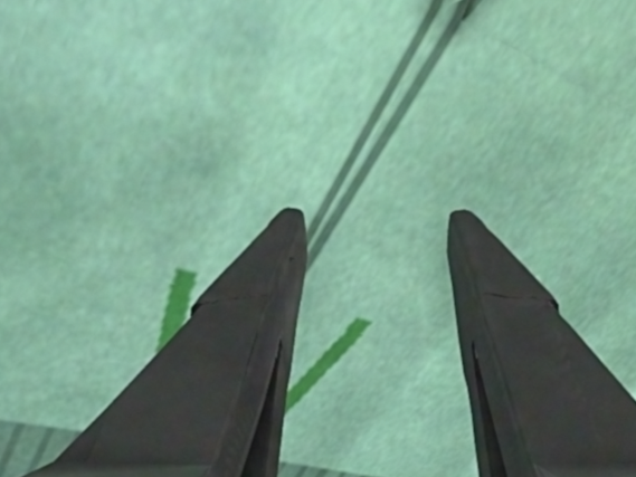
> Judging from the image, how far is the surface at x=64, y=370 from the surface at x=475, y=400? Roughly is fine.
about 11 centimetres
> Which of these is closer to the viewer: the surface at x=508, y=226 or the surface at x=112, y=89?
the surface at x=112, y=89
> From this vantage point, how far off is the surface at x=131, y=198? Roughly is fine.
about 16 centimetres
> how far away is the surface at x=547, y=11 from the camera in this shot
Roughly is fine.
about 15 centimetres
